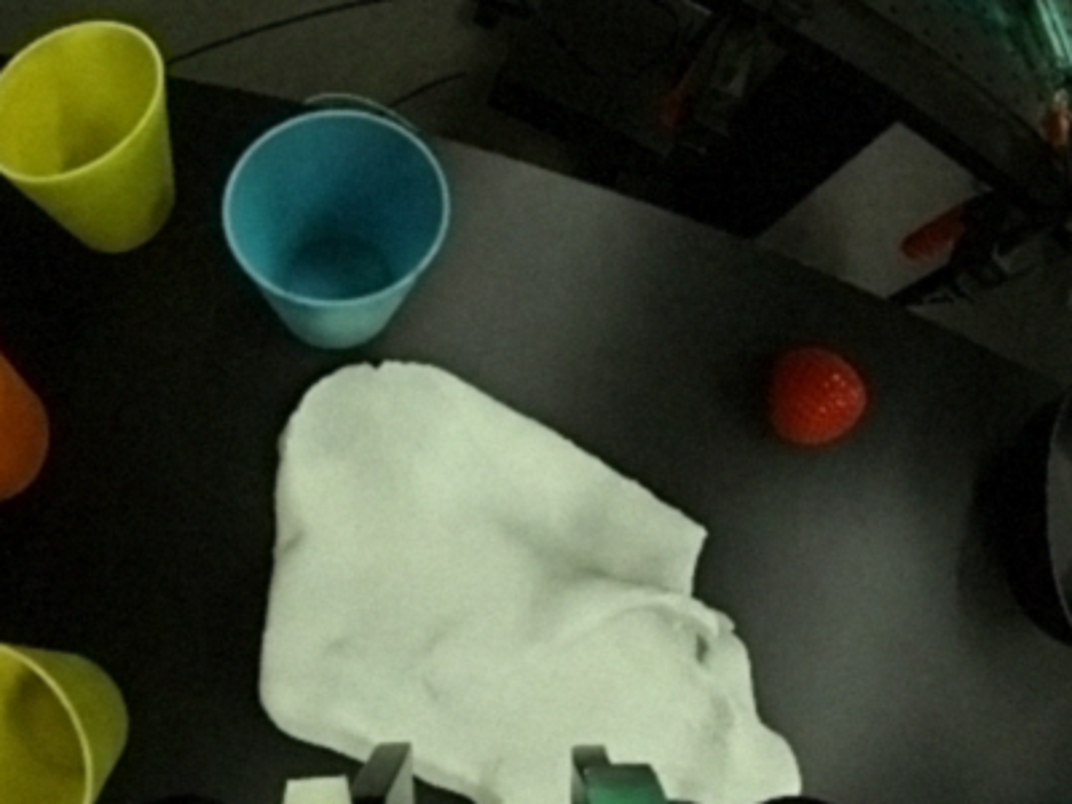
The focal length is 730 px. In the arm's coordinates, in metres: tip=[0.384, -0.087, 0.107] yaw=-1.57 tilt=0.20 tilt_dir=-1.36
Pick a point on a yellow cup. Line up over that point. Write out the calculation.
Yellow cup: at (73, 164)
Going straight down, the gripper lands at: (425, 692)
Offset right in the picture ~ -0.175 m
Offset up in the picture ~ 0.228 m
Picture right, in the arm's axes = (cos(yaw), sin(yaw)) = (cos(-1.57), sin(-1.57)) = (0.001, -1.000)
Picture up, in the arm's axes = (-sin(yaw), cos(yaw)) = (1.000, 0.001)
Move = offset right * picture right + offset up * picture up = -0.175 * (0.001, -1.000) + 0.228 * (1.000, 0.001) = (0.228, 0.175) m
Target = tip + move = (0.384, -0.087) + (0.228, 0.175) = (0.612, 0.088) m
Distance to move = sqrt(0.228**2 + 0.175**2) = 0.287 m
Lined up already (within 0.02 m)? 0.287 >= 0.02, so no
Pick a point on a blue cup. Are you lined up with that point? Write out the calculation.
Blue cup: at (309, 234)
Going straight down, the gripper lands at: (425, 692)
Offset right in the picture ~ -0.053 m
Offset up in the picture ~ 0.193 m
Picture right, in the arm's axes = (cos(yaw), sin(yaw)) = (cos(-1.57), sin(-1.57)) = (0.001, -1.000)
Picture up, in the arm's axes = (-sin(yaw), cos(yaw)) = (1.000, 0.001)
Move = offset right * picture right + offset up * picture up = -0.053 * (0.001, -1.000) + 0.193 * (1.000, 0.001) = (0.193, 0.053) m
Target = tip + move = (0.384, -0.087) + (0.193, 0.053) = (0.577, -0.034) m
Distance to move = sqrt(0.193**2 + 0.053**2) = 0.200 m
Lined up (within 0.02 m)? 0.200 >= 0.02, so no
